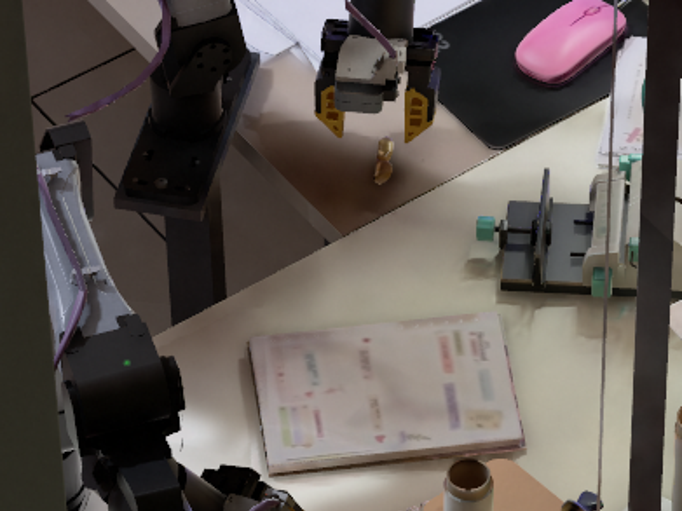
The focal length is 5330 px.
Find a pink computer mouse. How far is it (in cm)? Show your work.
Pixel: (559, 35)
Edges: (548, 15), (587, 64)
Size in pixels = √((587 − 548)² + (64 − 15)²) = 63 px
Real size ≈ 5.9 cm
Depth = focal length × real size ÷ size in pixels = 5330 × 5.9 ÷ 63 = 499.2 cm
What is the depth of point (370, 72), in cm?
461.1
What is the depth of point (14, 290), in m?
3.386
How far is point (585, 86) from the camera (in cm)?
478.8
